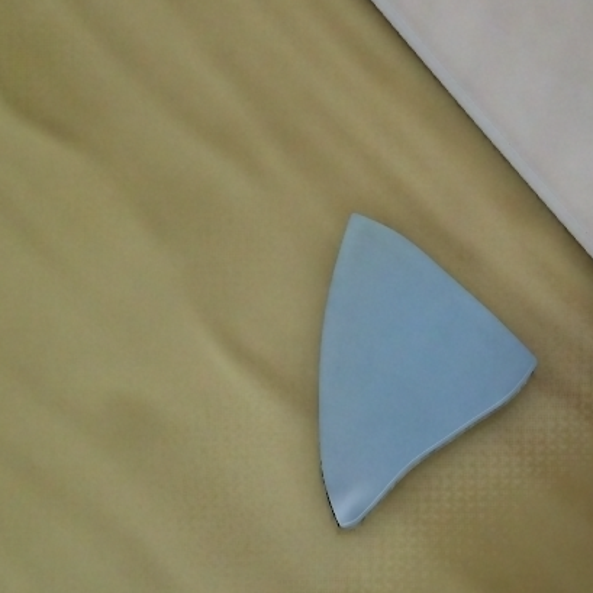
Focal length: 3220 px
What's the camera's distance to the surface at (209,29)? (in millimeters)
545
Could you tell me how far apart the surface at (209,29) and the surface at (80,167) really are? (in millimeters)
33
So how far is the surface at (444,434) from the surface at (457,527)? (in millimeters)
15
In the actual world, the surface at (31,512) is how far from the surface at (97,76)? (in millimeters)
77
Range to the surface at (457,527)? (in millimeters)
513
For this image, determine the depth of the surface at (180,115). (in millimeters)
539
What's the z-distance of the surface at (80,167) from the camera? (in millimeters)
536
